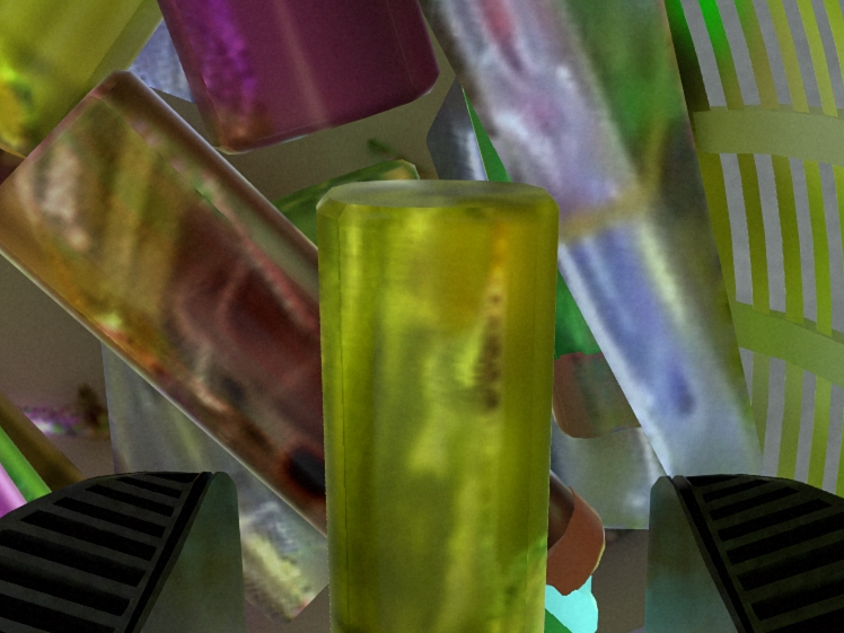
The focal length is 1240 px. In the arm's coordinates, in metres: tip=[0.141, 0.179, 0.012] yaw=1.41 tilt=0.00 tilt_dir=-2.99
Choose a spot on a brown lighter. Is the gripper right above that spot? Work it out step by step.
Brown lighter: at (168, 281)
Spot straight below the gripper: (445, 523)
Error right in the image ≈ -0.027 m
Error up in the image ≈ 0.021 m
Image right, in the arm's axes = (cos(yaw), sin(yaw)) = (cos(1.41), sin(1.41)) = (0.160, 0.987)
Image up, in the arm's axes = (-sin(yaw), cos(yaw)) = (-0.987, 0.160)
Move = error right × image right + error up × image up = -0.027 × (0.160, 0.987) + 0.021 × (-0.987, 0.160) = (-0.025, -0.023) m
Goal = tip + move = (0.141, 0.179) + (-0.025, -0.023) = (0.116, 0.156) m
Distance to move = √((-0.025)² + (-0.023)²) = 0.034 m
Lined up (within 0.02 m)? 0.034 ≥ 0.02, so no
